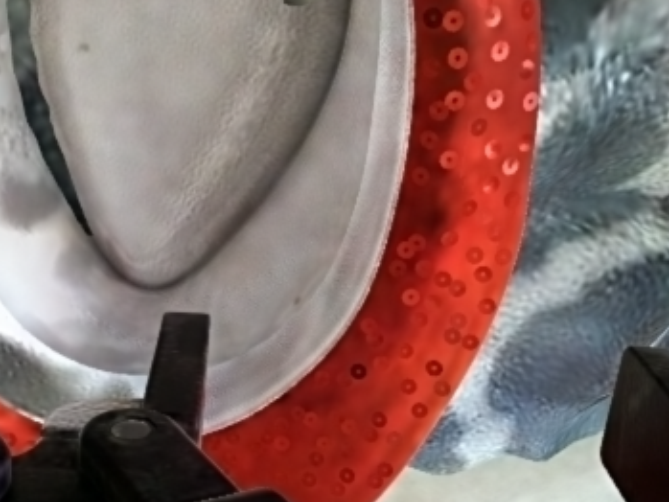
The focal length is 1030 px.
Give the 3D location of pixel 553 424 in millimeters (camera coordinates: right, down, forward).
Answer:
(84, 67, 394)

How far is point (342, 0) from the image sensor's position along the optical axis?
326mm

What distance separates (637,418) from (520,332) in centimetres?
23.4

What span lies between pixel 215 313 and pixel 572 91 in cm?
13.9

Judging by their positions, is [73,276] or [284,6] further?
[73,276]

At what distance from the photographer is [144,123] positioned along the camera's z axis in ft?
1.113

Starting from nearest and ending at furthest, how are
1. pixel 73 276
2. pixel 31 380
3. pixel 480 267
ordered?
pixel 480 267, pixel 31 380, pixel 73 276

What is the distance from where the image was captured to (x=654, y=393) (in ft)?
0.497

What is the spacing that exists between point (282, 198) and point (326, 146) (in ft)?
0.088

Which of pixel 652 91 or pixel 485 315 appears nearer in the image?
pixel 485 315

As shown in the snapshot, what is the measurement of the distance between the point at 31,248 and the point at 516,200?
16.5 centimetres

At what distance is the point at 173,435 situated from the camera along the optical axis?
113 mm

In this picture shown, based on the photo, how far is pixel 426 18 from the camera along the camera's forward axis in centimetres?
24.2

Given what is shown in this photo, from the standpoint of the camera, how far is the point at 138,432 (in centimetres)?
11.3

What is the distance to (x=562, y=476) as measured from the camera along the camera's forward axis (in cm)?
46.8

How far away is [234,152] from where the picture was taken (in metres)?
0.346

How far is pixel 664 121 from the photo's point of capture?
0.373 meters

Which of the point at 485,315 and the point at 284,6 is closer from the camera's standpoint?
the point at 485,315

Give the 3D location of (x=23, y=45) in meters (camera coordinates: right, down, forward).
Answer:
(-0.101, -0.067, 0.338)

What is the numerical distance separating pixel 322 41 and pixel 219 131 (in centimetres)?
4.4

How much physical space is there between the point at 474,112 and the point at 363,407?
92 mm

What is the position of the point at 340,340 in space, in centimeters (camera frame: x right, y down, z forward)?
(0.2, 2.5, 28.8)

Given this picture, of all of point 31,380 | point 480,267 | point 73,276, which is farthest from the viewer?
point 73,276
